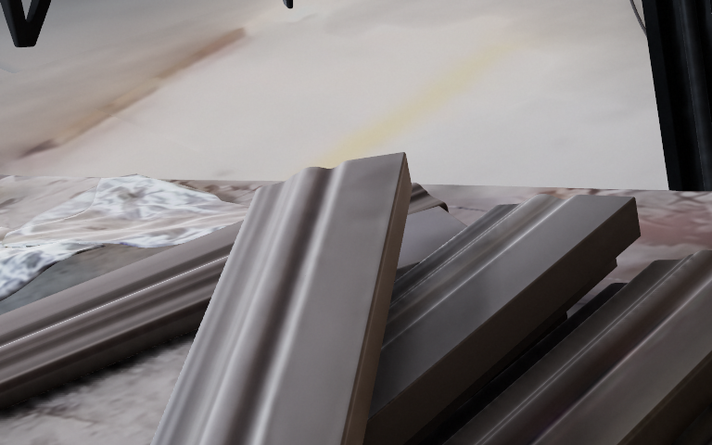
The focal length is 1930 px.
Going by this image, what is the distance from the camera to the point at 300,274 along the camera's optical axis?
0.83 metres

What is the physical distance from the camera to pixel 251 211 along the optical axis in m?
0.93

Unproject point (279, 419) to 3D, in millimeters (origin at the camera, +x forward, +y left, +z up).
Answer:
(688, 27, -70)

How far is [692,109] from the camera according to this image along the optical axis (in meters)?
1.71

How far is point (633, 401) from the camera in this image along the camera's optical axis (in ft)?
2.42

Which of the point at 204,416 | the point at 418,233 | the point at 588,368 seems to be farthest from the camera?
the point at 418,233

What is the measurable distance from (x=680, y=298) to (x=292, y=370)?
0.632 feet

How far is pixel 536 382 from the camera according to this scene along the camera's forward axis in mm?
784

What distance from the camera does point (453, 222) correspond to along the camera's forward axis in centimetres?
100.5

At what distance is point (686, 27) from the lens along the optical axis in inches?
65.62

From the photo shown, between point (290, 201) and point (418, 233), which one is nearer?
point (290, 201)

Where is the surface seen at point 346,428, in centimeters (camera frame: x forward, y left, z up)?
(67.2, 0.3, -7.2)

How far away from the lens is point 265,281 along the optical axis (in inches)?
32.31

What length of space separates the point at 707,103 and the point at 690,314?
917mm

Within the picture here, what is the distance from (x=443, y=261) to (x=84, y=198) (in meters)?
0.43

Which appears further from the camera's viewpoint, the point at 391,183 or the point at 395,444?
the point at 391,183

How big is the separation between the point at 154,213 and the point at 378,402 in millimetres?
464
